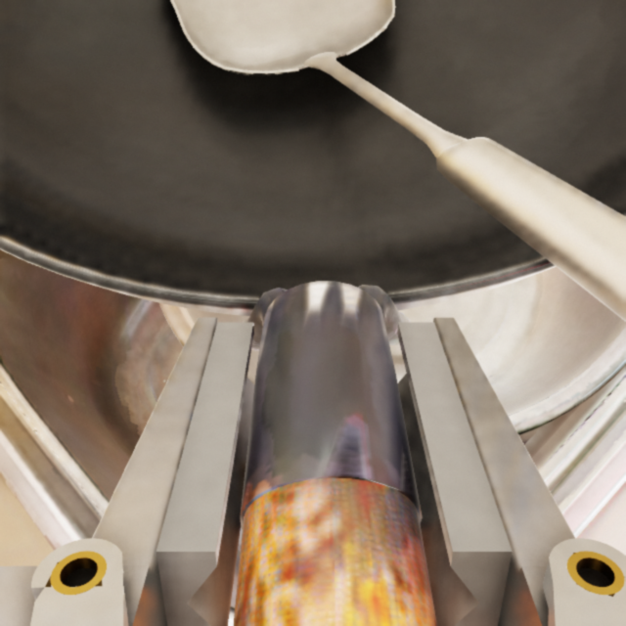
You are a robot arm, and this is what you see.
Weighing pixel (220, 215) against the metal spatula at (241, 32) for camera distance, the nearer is pixel (220, 215).
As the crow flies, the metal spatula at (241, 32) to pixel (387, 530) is 27.3 centimeters.
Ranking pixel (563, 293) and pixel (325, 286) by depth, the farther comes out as pixel (563, 293).
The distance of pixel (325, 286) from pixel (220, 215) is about 14.0 centimeters.
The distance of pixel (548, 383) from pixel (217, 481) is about 35.5 centimeters.
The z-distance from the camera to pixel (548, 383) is 41.1 centimeters.
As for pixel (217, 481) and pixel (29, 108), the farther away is pixel (29, 108).
